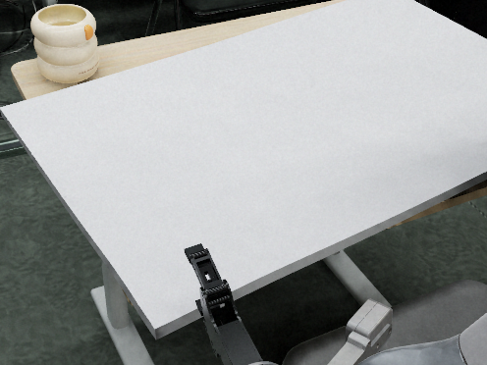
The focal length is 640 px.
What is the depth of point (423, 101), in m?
0.985
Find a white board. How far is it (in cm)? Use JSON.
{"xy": [388, 106], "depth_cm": 97.6}
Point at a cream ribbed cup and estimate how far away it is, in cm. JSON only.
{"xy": [71, 64], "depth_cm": 104.2}
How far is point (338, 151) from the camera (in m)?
0.900
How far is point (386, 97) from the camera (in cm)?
99.2
